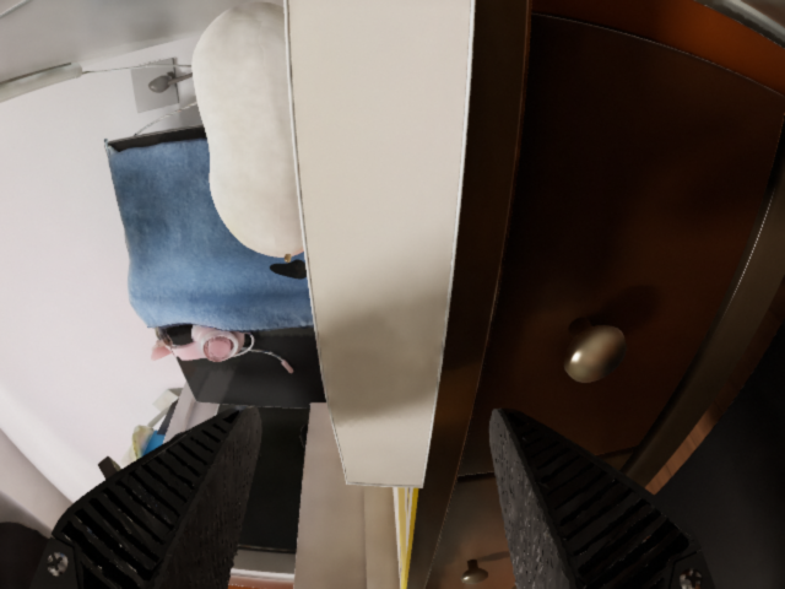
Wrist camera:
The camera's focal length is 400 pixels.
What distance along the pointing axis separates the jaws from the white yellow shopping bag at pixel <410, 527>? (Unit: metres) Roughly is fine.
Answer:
Roughly 0.03 m.
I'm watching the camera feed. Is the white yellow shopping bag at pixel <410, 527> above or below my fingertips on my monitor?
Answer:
In the photo, the white yellow shopping bag at pixel <410, 527> is below the fingertips.
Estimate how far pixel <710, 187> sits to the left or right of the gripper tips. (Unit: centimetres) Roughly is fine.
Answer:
13 cm right, more or less.
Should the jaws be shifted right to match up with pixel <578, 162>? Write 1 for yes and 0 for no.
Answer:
1
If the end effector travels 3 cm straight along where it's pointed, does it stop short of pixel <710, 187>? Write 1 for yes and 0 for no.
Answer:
1
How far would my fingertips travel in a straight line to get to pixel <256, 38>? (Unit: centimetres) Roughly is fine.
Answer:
About 9 cm from pixel <256, 38>.
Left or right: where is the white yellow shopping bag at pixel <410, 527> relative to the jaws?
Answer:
My answer: right.
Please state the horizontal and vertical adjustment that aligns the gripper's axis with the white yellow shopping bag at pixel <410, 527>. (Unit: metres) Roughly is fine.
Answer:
It's 0.01 m right and 0.12 m down.
